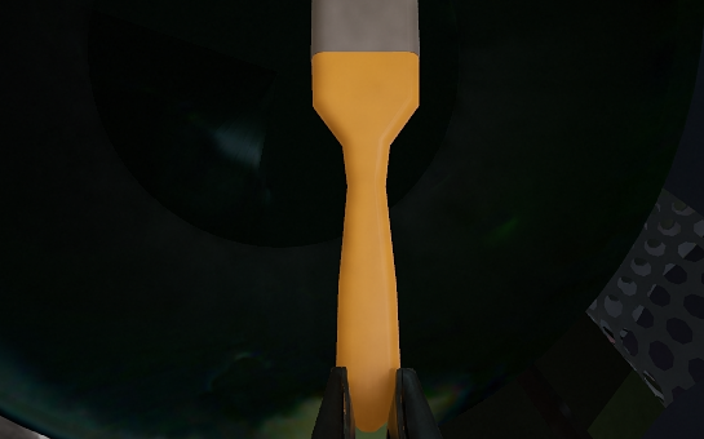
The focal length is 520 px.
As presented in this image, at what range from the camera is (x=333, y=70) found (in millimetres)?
134

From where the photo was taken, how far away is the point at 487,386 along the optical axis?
0.217 m

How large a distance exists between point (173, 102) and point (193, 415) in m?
0.255

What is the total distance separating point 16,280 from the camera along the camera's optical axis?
0.245 metres

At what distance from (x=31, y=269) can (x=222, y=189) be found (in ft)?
0.587

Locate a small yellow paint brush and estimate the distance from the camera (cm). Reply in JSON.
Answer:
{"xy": [366, 67], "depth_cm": 13.4}

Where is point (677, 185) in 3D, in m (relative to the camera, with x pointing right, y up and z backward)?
(0.154, 0.016, -0.250)

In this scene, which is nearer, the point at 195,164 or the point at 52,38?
the point at 52,38

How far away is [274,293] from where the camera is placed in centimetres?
35.2

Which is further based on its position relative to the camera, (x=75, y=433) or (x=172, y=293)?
(x=172, y=293)

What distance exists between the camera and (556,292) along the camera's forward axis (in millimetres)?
213

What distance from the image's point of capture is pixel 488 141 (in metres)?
0.336

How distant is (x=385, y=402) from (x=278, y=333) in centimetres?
19.5

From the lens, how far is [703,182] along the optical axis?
234 mm

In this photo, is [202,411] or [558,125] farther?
[558,125]

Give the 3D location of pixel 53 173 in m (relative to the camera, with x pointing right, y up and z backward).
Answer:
(-0.182, 0.028, -0.318)

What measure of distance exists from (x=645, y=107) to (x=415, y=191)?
23.2 centimetres

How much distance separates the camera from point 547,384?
118.8 cm
